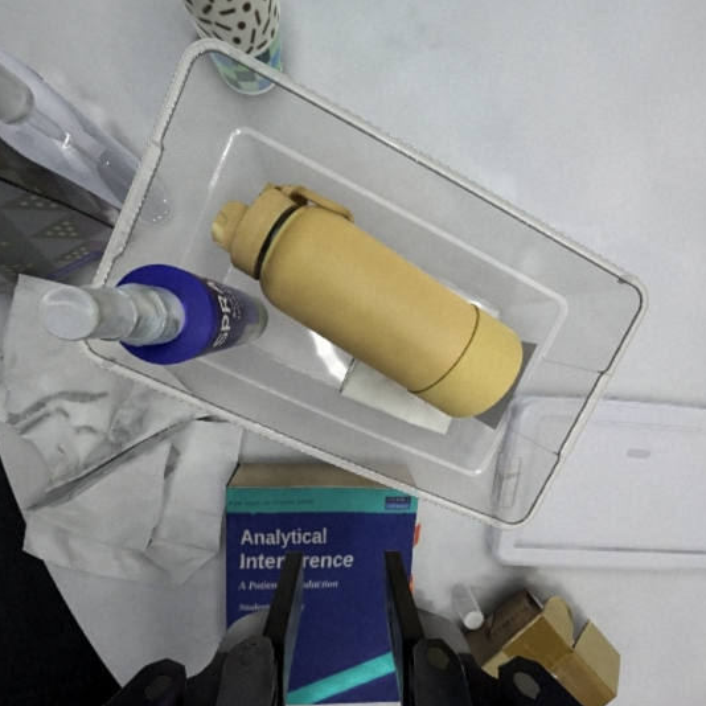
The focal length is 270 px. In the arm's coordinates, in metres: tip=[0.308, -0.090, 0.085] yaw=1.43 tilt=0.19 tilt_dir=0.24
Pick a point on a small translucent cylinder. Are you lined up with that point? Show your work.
Small translucent cylinder: at (460, 600)
Going straight down, the gripper lands at: (331, 416)
Error right in the image ≈ 0.145 m
Error up in the image ≈ -0.215 m
Image right, in the arm's axes = (cos(yaw), sin(yaw)) = (cos(1.43), sin(1.43)) = (0.140, 0.990)
Image up, in the arm's axes = (-sin(yaw), cos(yaw)) = (-0.990, 0.140)
Move = error right × image right + error up × image up = 0.145 × (0.140, 0.990) + (-0.215) × (-0.990, 0.140) = (0.233, 0.113) m
Goal = tip + move = (0.308, -0.090) + (0.233, 0.113) = (0.541, 0.023) m
Distance to move = √(0.233² + 0.113²) = 0.259 m
Lined up (within 0.02 m)? 0.259 ≥ 0.02, so no
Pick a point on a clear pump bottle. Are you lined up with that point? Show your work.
Clear pump bottle: at (99, 169)
Going straight down, the gripper lands at: (331, 416)
Error right in the image ≈ -0.155 m
Error up in the image ≈ 0.205 m
Image right, in the arm's axes = (cos(yaw), sin(yaw)) = (cos(1.43), sin(1.43)) = (0.140, 0.990)
Image up, in the arm's axes = (-sin(yaw), cos(yaw)) = (-0.990, 0.140)
Move = error right × image right + error up × image up = -0.155 × (0.140, 0.990) + 0.205 × (-0.990, 0.140) = (-0.225, -0.125) m
Goal = tip + move = (0.308, -0.090) + (-0.225, -0.125) = (0.083, -0.215) m
Distance to move = √((-0.225)² + (-0.125)²) = 0.257 m
Lined up (within 0.02 m)? 0.257 ≥ 0.02, so no
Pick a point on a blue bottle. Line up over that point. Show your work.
Blue bottle: at (214, 315)
Going straight down, the gripper lands at: (331, 416)
Error right in the image ≈ -0.064 m
Error up in the image ≈ 0.107 m
Image right, in the arm's axes = (cos(yaw), sin(yaw)) = (cos(1.43), sin(1.43)) = (0.140, 0.990)
Image up, in the arm's axes = (-sin(yaw), cos(yaw)) = (-0.990, 0.140)
Move = error right × image right + error up × image up = -0.064 × (0.140, 0.990) + 0.107 × (-0.990, 0.140) = (-0.115, -0.048) m
Goal = tip + move = (0.308, -0.090) + (-0.115, -0.048) = (0.193, -0.138) m
Distance to move = √((-0.115)² + (-0.048)²) = 0.125 m
Lined up already (within 0.02 m)? 0.125 ≥ 0.02, so no
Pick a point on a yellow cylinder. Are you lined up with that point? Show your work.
Yellow cylinder: at (402, 321)
Going straight down, the gripper lands at: (331, 416)
Error right in the image ≈ 0.049 m
Error up in the image ≈ 0.103 m
Image right, in the arm's axes = (cos(yaw), sin(yaw)) = (cos(1.43), sin(1.43)) = (0.140, 0.990)
Image up, in the arm's axes = (-sin(yaw), cos(yaw)) = (-0.990, 0.140)
Move = error right × image right + error up × image up = 0.049 × (0.140, 0.990) + 0.103 × (-0.990, 0.140) = (-0.095, 0.063) m
Goal = tip + move = (0.308, -0.090) + (-0.095, 0.063) = (0.213, -0.027) m
Distance to move = √((-0.095)² + 0.063²) = 0.114 m
Lined up (within 0.02 m)? 0.114 ≥ 0.02, so no
